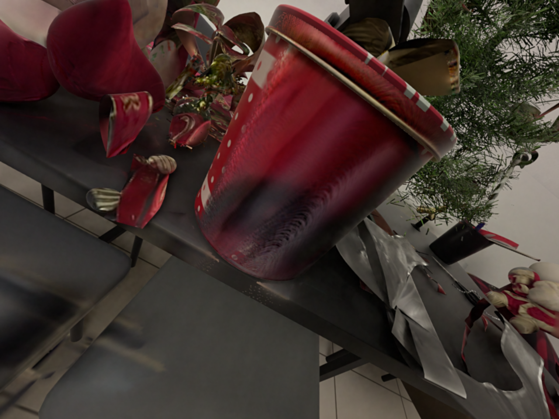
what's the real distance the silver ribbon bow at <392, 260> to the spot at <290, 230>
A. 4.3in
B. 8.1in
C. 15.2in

B

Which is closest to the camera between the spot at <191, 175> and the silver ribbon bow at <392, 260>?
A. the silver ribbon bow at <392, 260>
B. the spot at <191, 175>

B

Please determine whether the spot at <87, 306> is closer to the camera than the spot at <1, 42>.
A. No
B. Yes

A

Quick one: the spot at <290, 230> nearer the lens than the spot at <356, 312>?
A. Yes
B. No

A

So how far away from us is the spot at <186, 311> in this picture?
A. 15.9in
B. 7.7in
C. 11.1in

A

